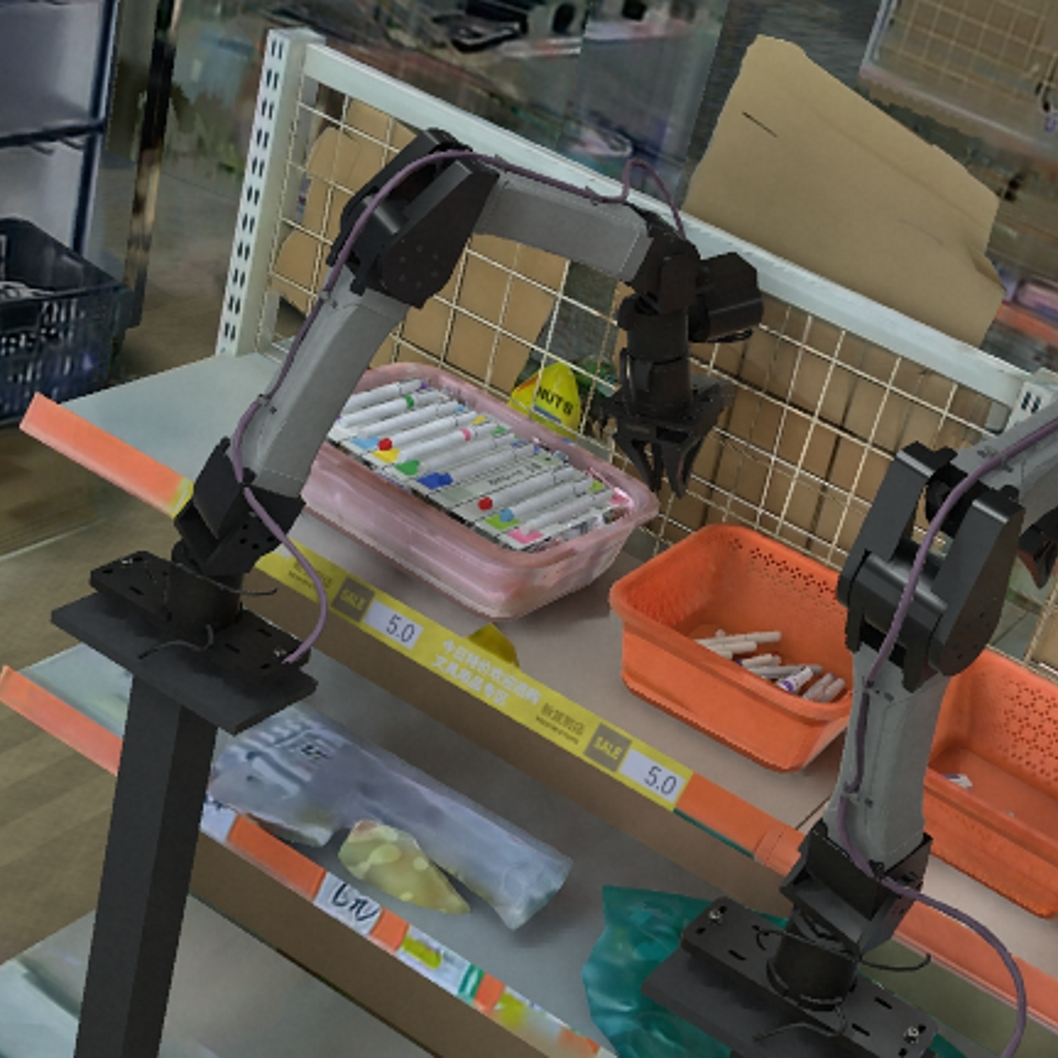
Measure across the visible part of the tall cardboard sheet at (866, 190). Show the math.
Physical size ≈ 16.9 cm
Opposite edges: (826, 278), (898, 122)
Size in pixels = sqrt((898 - 826)^2 + (278 - 122)^2) = 172 px
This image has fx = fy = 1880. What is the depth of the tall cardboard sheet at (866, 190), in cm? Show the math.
Depth = focal length * physical size / size in pixels = 1880 * 16.9 / 172 = 184.7 cm
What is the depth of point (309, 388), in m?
1.541
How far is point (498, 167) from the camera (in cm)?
154.7
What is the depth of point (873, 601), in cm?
122.4
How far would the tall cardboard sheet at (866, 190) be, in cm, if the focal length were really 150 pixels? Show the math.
Depth = focal length * physical size / size in pixels = 150 * 16.9 / 172 = 14.7 cm
